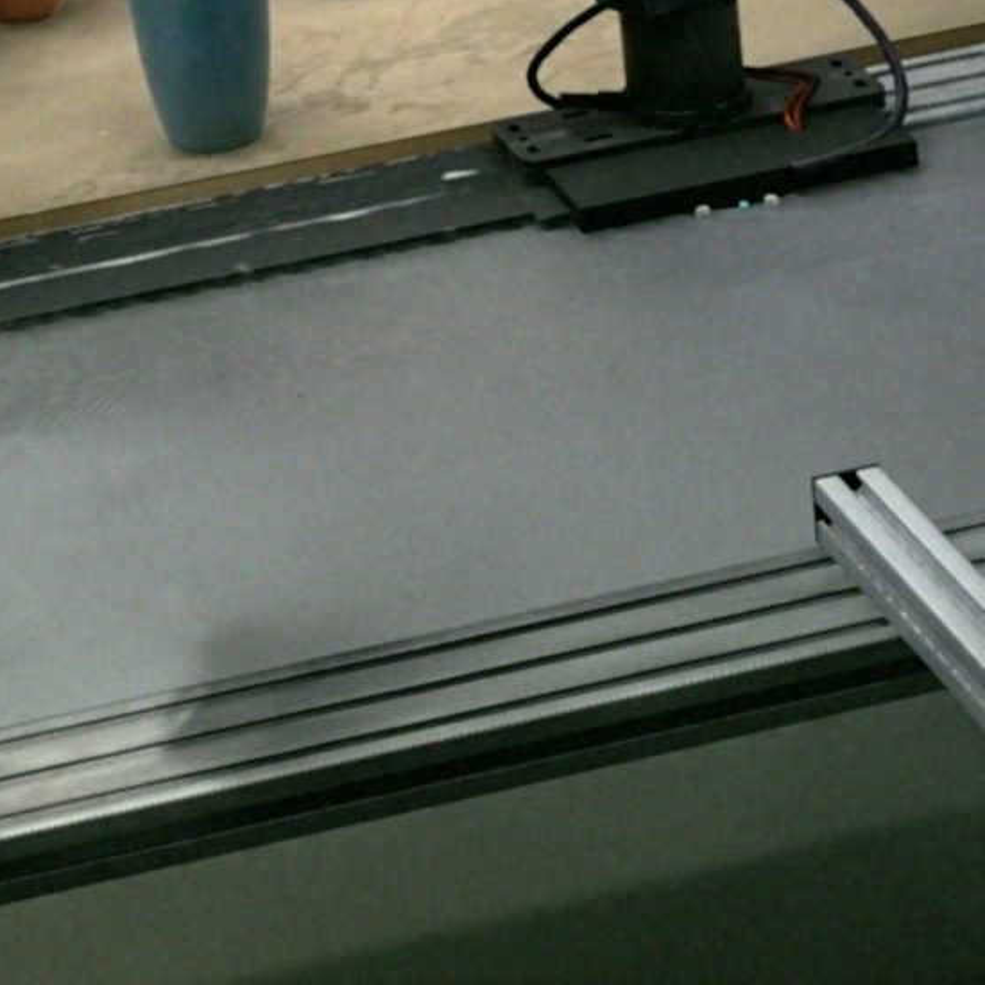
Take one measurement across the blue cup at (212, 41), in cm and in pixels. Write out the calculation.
Physical size ≈ 7.2 cm
Endpoints: (138, 55), (270, 31)
Apparent size = √((270 − 138)² + (55 − 31)²) = 134 px
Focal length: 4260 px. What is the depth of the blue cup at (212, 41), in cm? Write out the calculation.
Depth = focal length × physical size ÷ apparent size = 4260 × 7.2 ÷ 134 = 228.9 cm
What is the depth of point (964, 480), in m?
1.836
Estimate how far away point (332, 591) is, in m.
1.807
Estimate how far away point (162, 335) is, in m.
2.082
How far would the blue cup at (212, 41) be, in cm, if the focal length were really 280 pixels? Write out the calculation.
Depth = focal length × physical size ÷ apparent size = 280 × 7.2 ÷ 134 = 15.0 cm
